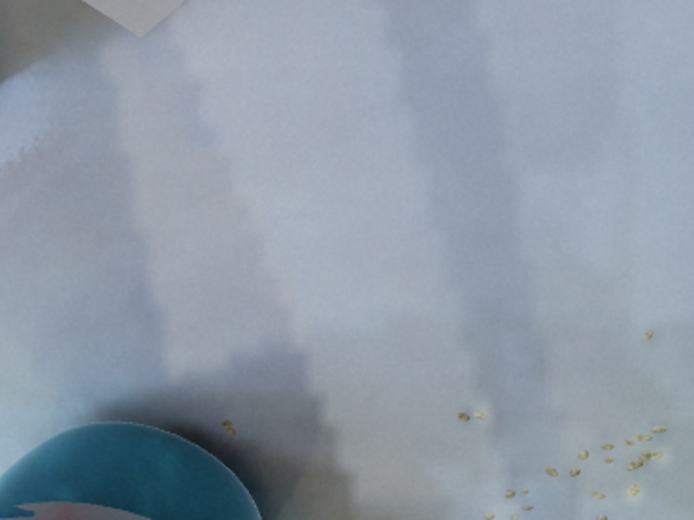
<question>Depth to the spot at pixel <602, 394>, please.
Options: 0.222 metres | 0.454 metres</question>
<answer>0.222 metres</answer>
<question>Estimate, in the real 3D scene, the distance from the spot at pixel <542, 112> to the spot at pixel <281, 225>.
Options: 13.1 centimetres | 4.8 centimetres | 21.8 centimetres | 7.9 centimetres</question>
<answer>7.9 centimetres</answer>
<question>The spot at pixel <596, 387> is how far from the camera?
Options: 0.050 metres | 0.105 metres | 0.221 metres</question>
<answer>0.221 metres</answer>
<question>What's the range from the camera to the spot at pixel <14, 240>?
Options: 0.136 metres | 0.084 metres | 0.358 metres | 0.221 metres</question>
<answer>0.221 metres</answer>
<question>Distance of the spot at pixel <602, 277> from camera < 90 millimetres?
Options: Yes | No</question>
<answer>No</answer>
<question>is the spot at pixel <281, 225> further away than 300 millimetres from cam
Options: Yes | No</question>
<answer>No</answer>
